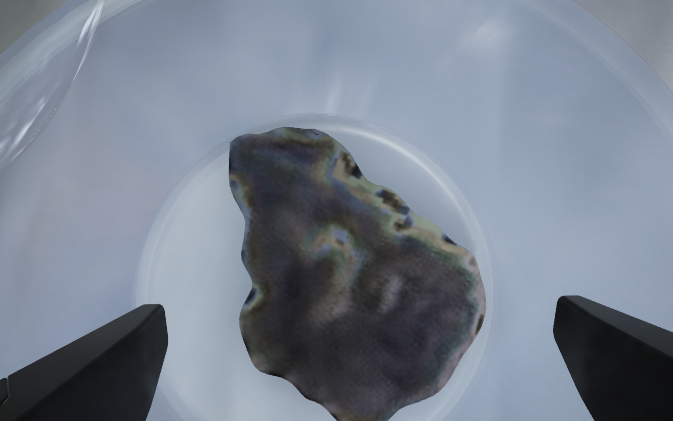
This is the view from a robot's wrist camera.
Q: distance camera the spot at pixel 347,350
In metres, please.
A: About 0.152 meters.
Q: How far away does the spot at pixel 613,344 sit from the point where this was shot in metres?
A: About 0.090 meters.
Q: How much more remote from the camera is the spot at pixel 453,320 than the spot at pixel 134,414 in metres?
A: About 0.062 meters further away.
